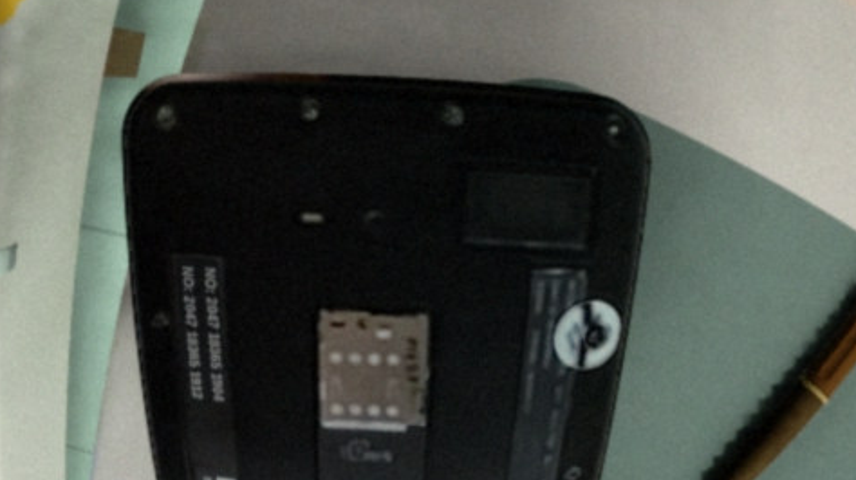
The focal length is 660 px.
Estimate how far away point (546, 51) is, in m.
0.114
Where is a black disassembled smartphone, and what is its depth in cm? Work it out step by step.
Position in the image: (309, 419)
Opposite edges: (146, 417), (608, 438)
Span in pixels = sqrt((608 - 146)^2 + (438 - 417)^2) = 462 px
Real span: about 6.9 cm
Depth = focal length * real span / span in pixels = 660 * 6.9 / 462 = 9.9 cm
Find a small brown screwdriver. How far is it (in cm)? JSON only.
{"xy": [811, 385], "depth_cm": 13.0}
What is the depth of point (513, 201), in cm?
8.0
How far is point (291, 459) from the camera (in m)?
0.092
